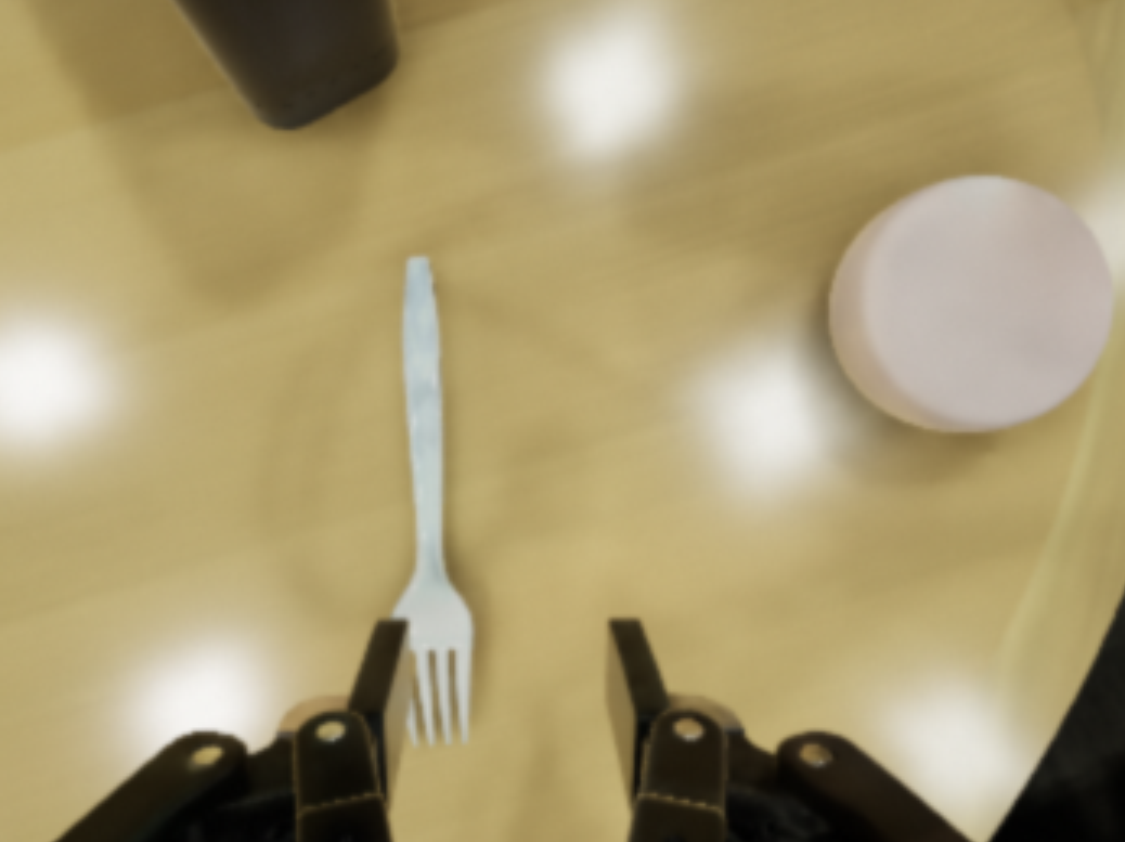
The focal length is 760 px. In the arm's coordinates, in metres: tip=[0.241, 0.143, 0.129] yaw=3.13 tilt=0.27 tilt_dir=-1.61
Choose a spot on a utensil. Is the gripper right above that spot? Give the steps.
Utensil: pixel (434, 619)
Where the gripper would land: (505, 584)
Error right in the image ≈ -0.023 m
Error up in the image ≈ -0.007 m
Image right, in the arm's axes = (cos(yaw), sin(yaw)) = (cos(3.13), sin(3.13)) = (-1.000, 0.012)
Image up, in the arm's axes = (-sin(yaw), cos(yaw)) = (-0.012, -1.000)
Move = error right · image right + error up · image up = -0.023 · (-1.000, 0.012) + (-0.007) · (-0.012, -1.000) = (0.023, 0.007) m
Goal = tip + move = (0.241, 0.143) + (0.023, 0.007) = (0.264, 0.150) m
Distance to move = √(0.023² + 0.007²) = 0.024 m
Lined up (within 0.02 m)? 0.024 ≥ 0.02, so no
